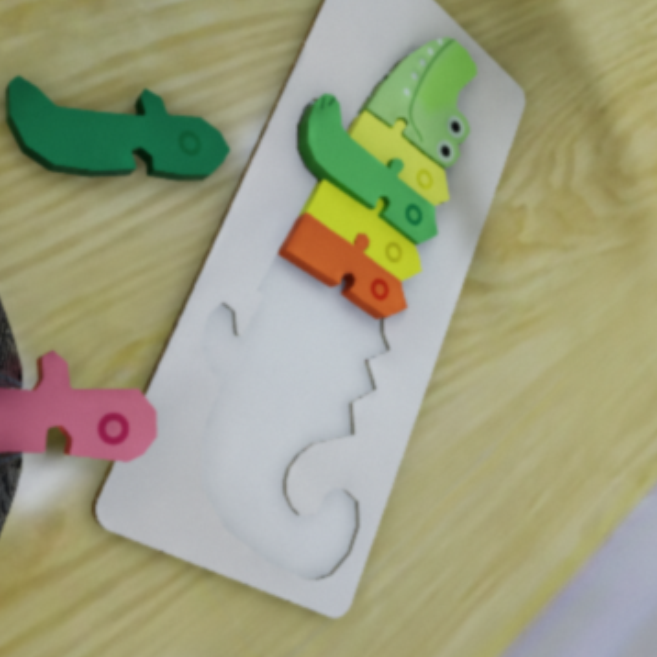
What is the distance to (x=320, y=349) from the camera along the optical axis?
30.6cm

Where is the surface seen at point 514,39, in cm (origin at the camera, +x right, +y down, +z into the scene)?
(10.1, -15.8, 41.4)

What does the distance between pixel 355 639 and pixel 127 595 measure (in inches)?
4.47

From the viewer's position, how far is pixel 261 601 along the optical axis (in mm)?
275

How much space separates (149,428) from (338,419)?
0.116 meters

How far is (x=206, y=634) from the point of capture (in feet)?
0.849

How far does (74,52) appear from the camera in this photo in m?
0.261

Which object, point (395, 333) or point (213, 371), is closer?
point (213, 371)

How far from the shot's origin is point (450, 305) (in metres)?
0.352

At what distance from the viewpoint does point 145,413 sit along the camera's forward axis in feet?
0.684

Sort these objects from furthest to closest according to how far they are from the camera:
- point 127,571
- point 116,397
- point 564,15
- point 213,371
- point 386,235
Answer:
point 564,15 → point 386,235 → point 213,371 → point 127,571 → point 116,397

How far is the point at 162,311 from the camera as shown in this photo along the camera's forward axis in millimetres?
267

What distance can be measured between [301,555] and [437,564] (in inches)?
3.30

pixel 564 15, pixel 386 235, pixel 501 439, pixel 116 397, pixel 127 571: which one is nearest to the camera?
pixel 116 397

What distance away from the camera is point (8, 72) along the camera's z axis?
9.65 inches

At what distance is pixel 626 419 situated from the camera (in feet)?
1.435

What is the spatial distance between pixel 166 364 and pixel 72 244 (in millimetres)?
56

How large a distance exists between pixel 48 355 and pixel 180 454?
8.0cm

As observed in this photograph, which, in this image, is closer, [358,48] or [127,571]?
[127,571]

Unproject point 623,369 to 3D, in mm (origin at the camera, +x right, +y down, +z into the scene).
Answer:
(178, 28, 440)

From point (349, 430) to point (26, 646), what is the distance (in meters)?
0.160

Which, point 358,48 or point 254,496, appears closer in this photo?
point 254,496

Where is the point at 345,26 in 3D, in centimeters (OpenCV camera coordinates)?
(0.6, -13.7, 33.4)
